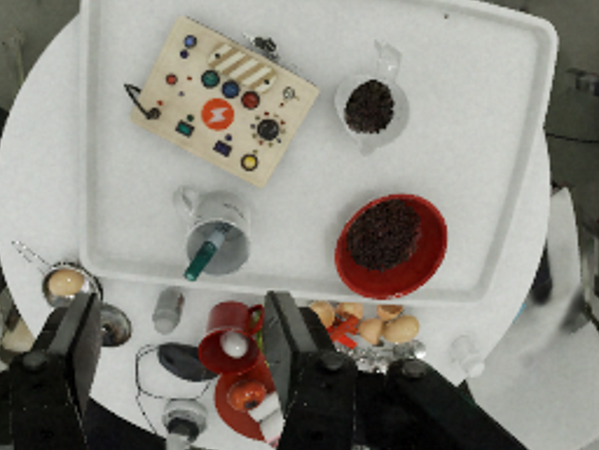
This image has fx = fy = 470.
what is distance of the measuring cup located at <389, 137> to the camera 21.9 in
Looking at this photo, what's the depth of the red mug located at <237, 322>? 26.4 in
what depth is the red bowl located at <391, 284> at 27.2 in
